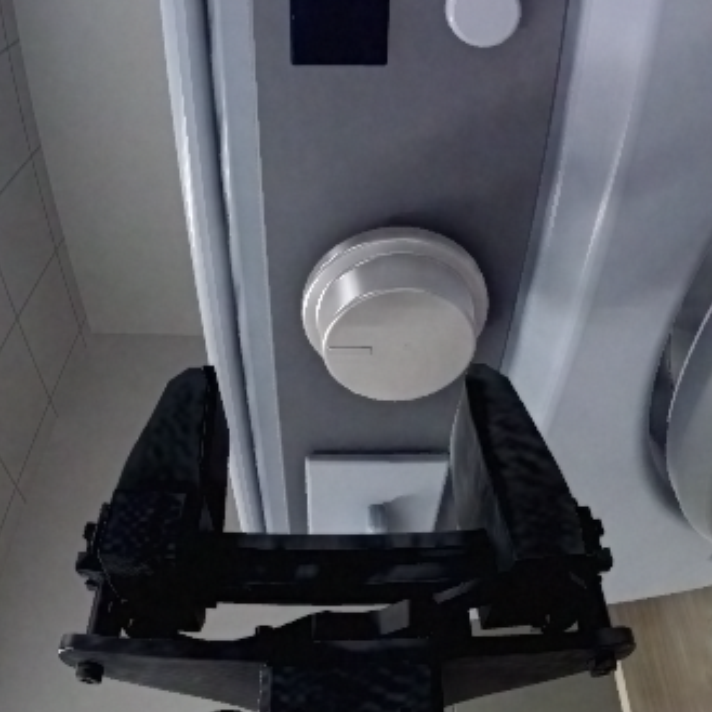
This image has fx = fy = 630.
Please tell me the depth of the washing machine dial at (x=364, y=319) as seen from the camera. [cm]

~15 cm

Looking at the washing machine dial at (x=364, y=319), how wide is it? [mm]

~49 mm

